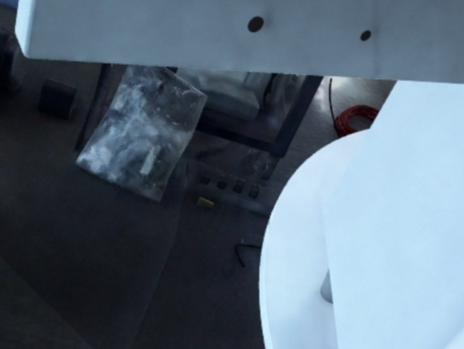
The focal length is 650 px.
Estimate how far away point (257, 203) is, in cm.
195.2
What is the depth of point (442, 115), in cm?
44.0
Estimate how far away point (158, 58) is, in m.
0.139
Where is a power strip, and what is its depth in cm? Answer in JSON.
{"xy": [233, 185], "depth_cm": 198.0}
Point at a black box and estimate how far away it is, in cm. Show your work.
Pixel: (55, 104)
Endpoints: (39, 94), (72, 105)
Size in the image = √((72 - 39)² + (105 - 94)²) = 35 px
True size ≈ 10.3 cm
Distance = focal length × true size / size in the image = 650 × 10.3 / 35 = 191.3 cm
